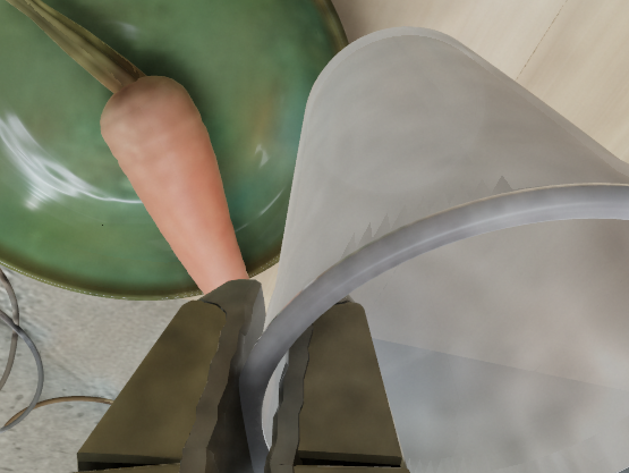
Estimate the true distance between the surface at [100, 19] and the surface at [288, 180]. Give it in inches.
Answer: Estimated: 4 in.
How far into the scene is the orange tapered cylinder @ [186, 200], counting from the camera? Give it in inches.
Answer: It's 10 in away.
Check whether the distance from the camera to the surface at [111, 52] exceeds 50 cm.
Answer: no
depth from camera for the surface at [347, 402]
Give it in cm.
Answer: The surface at [347, 402] sits about 9 cm away.
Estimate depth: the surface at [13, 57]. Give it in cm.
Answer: 25 cm, roughly.
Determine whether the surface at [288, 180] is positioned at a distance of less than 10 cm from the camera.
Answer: no
